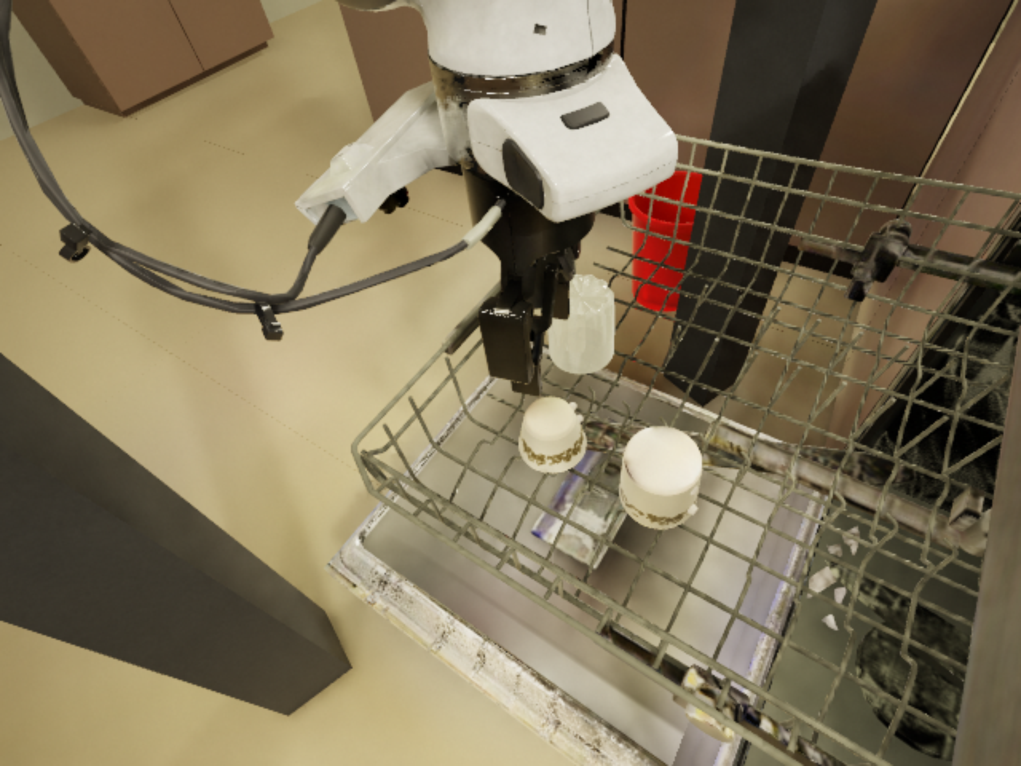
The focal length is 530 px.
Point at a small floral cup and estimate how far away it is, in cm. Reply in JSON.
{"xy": [650, 493], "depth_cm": 41.6}
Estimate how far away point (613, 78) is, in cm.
24.0
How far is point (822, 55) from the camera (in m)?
0.632
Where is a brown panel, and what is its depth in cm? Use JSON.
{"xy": [999, 71], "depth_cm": 82.0}
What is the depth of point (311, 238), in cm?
26.1
